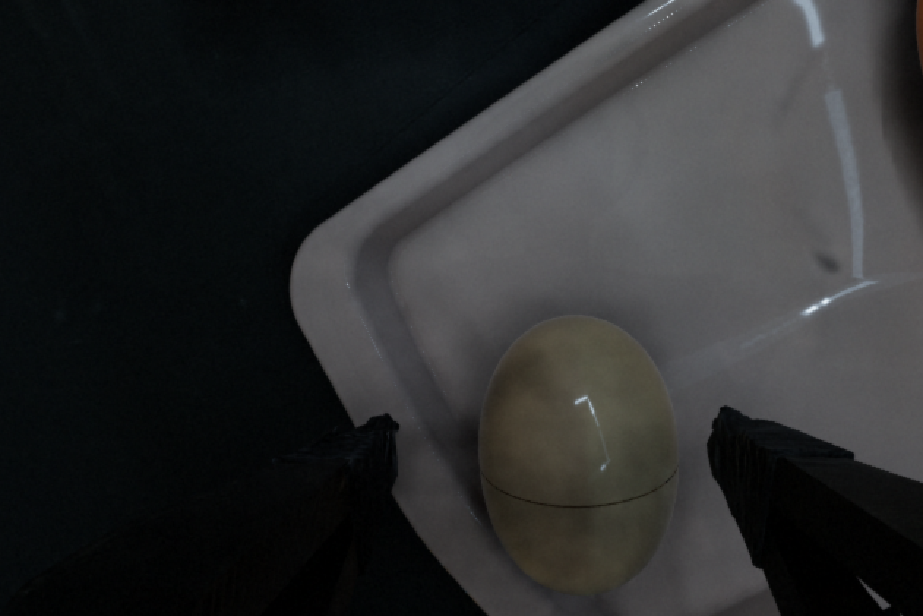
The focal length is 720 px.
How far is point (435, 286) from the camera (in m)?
0.170
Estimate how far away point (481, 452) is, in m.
0.149
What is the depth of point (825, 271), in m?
0.165
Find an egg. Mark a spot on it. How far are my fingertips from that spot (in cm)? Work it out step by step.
Where the fingertips would meet: at (554, 426), depth ≈ 14.9 cm
Egg: at (582, 413), depth ≈ 13.4 cm
Forward = object depth - fingertip depth = 13.4 - 14.9 = -1.5 cm
Right of the fingertips ≈ 0.4 cm
Down from the fingertips ≈ -0.5 cm
Total distance = √(forward² + right² + down²) = √((-1.5)² + 0.4² + (-0.5)²) = 1.6 cm
